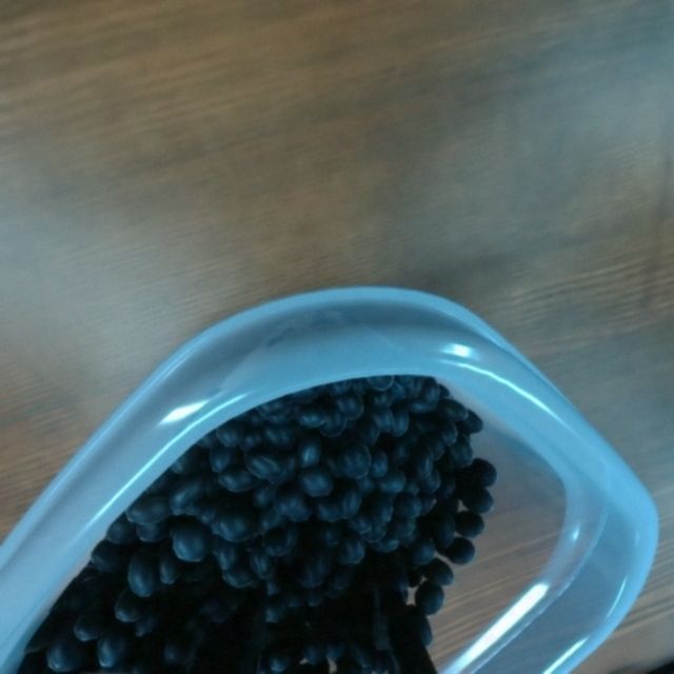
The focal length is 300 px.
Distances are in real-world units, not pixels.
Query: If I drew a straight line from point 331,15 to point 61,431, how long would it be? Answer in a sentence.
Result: The 3D distance between point 331,15 and point 61,431 comes to 16.4 cm.
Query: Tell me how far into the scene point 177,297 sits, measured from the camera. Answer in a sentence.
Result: The camera sees point 177,297 at a depth of 10.4 cm.
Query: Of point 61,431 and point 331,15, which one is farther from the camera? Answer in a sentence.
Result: Out of point 331,15 and point 61,431, the one further from the camera is point 61,431.
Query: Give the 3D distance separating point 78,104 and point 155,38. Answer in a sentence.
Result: Point 78,104 and point 155,38 are 2.8 cm apart.
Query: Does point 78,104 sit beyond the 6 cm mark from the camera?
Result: Yes
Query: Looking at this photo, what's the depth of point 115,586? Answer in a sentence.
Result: The camera's distance to point 115,586 comes out to 8.6 cm.
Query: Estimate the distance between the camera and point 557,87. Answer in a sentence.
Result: Point 557,87 has a depth from the camera of 10.3 cm.
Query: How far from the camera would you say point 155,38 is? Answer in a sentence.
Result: Point 155,38 sits 8.2 cm from the camera.
